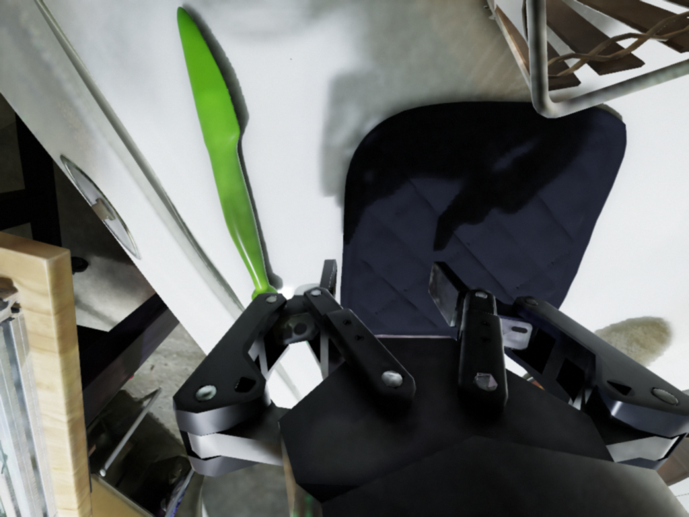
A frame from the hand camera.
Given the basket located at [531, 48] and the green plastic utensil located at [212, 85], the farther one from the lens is the green plastic utensil.
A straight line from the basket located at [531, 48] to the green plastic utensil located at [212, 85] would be 0.149 m long.
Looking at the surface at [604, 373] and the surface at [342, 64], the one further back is the surface at [342, 64].
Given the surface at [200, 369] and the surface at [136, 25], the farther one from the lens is the surface at [136, 25].
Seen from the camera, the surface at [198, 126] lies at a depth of 0.168 m.
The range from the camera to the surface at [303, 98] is 0.162 m.
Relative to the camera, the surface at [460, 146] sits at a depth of 0.165 m.
